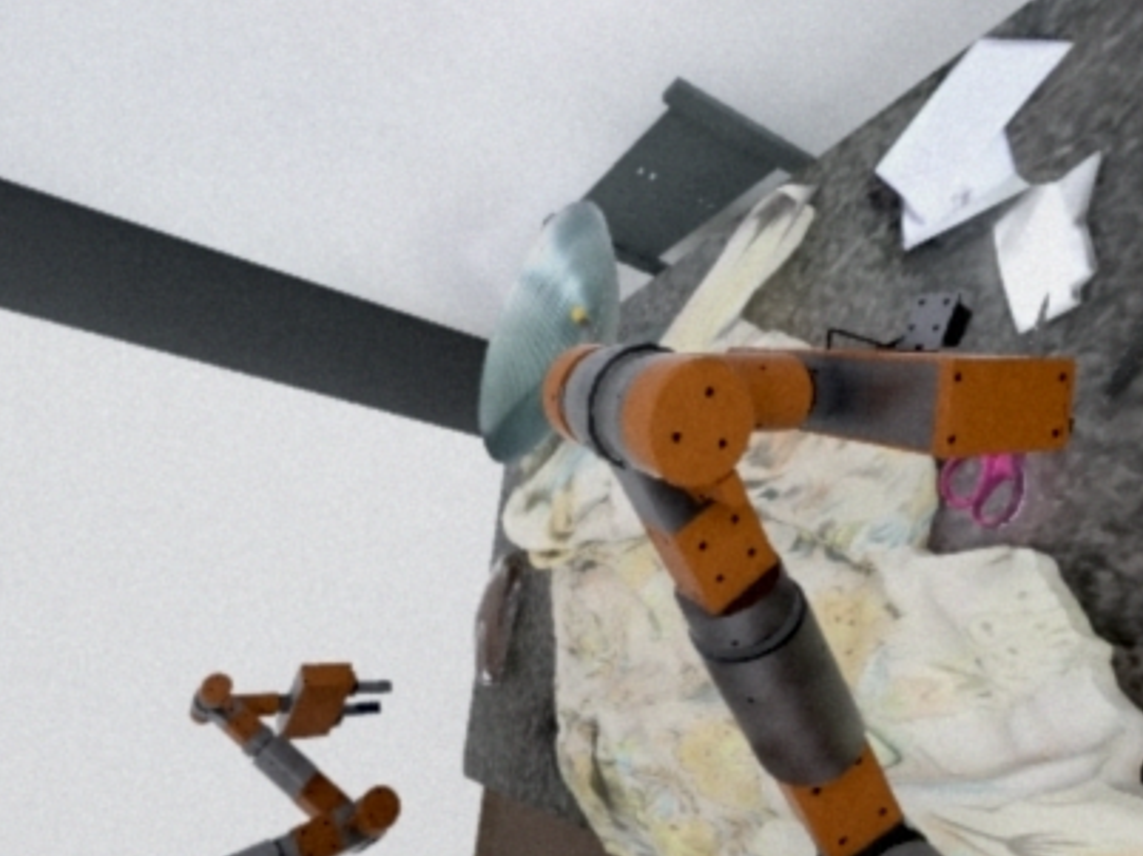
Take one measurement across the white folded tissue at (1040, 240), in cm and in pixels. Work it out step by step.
Physical size ≈ 7.6 cm
Edge pixels: (995, 238), (1091, 243)
Size in pixels = √((1091 − 995)² + (243 − 238)²) = 96 px
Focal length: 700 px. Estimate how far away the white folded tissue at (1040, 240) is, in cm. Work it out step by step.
Depth = focal length × physical size / size in pixels = 700 × 7.6 / 96 = 55.4 cm
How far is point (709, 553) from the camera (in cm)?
28.8
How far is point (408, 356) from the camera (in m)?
2.032
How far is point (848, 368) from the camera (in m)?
0.348
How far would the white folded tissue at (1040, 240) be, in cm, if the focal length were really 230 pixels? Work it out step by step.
Depth = focal length × physical size / size in pixels = 230 × 7.6 / 96 = 18.2 cm
